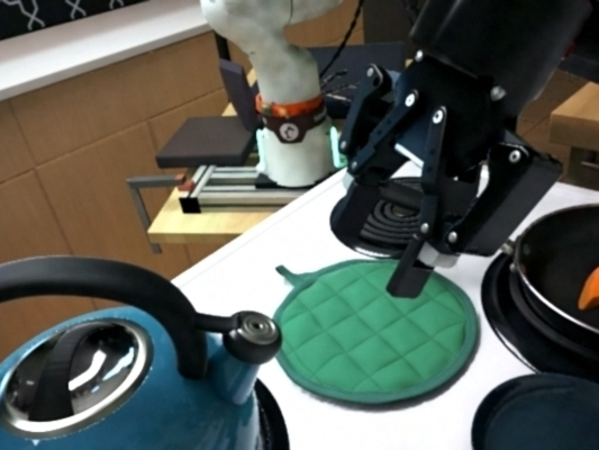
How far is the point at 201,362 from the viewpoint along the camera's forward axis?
318 millimetres

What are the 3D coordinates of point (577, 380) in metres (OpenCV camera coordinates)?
(0.209, 0.117, 0.388)

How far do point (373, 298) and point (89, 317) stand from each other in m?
0.26

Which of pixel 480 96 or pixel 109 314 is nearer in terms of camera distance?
pixel 480 96

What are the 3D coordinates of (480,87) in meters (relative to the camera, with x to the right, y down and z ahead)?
(0.088, -0.067, 0.250)

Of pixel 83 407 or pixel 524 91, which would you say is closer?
pixel 524 91

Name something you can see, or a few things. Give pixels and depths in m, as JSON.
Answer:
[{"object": "blue kettle", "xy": [183, 393], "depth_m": 0.314}, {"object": "dark flat block", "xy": [206, 142], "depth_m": 1.172}, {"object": "green pot holder", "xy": [321, 315], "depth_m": 0.508}]

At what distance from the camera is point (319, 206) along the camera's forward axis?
0.69 m

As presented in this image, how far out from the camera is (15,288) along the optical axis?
0.894 ft

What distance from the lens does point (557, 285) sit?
486mm

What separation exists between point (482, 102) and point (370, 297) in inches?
11.72

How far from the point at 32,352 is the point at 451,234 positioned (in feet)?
0.90

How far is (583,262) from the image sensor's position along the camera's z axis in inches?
19.97

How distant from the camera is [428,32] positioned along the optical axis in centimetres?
24.9

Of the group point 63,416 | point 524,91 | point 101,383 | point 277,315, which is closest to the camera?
point 524,91

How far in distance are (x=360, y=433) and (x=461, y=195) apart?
22.3 cm

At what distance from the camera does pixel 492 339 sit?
18.15 inches

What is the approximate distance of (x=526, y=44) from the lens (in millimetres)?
231
